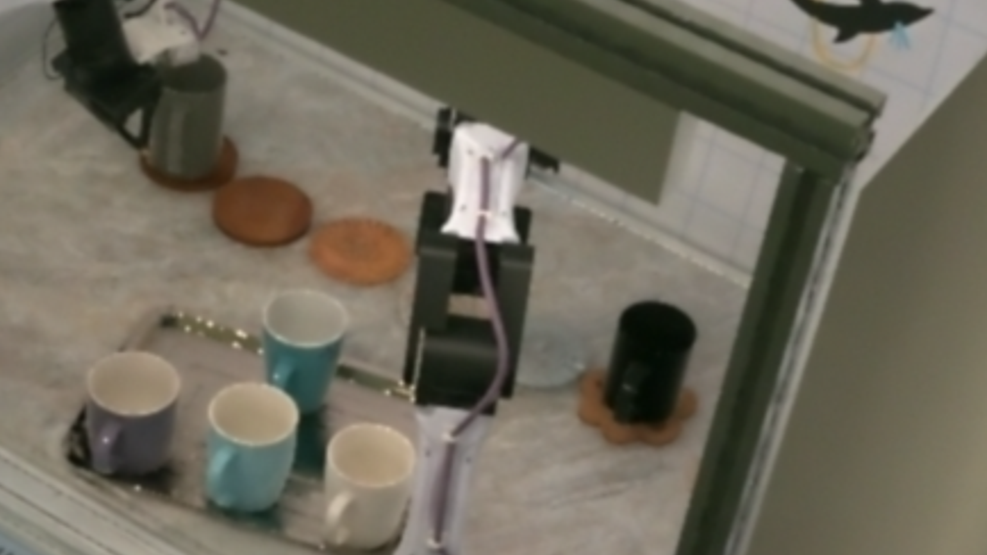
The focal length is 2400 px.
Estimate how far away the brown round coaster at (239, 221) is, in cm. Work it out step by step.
True span ≈ 10.9 cm
Edges: (212, 211), (313, 211)
Apparent span = 313 − 212 = 101 px
Depth = focal length × true span / apparent span = 2400 × 10.9 / 101 = 259.0 cm
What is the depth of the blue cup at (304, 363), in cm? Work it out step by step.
True span ≈ 12.3 cm
Edges: (304, 288), (304, 413)
Apparent span = 413 − 288 = 125 px
Depth = focal length × true span / apparent span = 2400 × 12.3 / 125 = 236.2 cm
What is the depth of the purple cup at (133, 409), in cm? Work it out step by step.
True span ≈ 11.5 cm
Edges: (133, 352), (133, 473)
Apparent span = 473 − 352 = 121 px
Depth = focal length × true span / apparent span = 2400 × 11.5 / 121 = 228.1 cm
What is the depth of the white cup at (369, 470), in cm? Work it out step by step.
True span ≈ 11.5 cm
Edges: (360, 547), (375, 425)
Apparent span = √((375 − 360)² + (547 − 425)²) = 123 px
Depth = focal length × true span / apparent span = 2400 × 11.5 / 123 = 224.4 cm
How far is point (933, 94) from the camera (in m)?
2.40
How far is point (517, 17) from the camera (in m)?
1.24
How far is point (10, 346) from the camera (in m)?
2.40
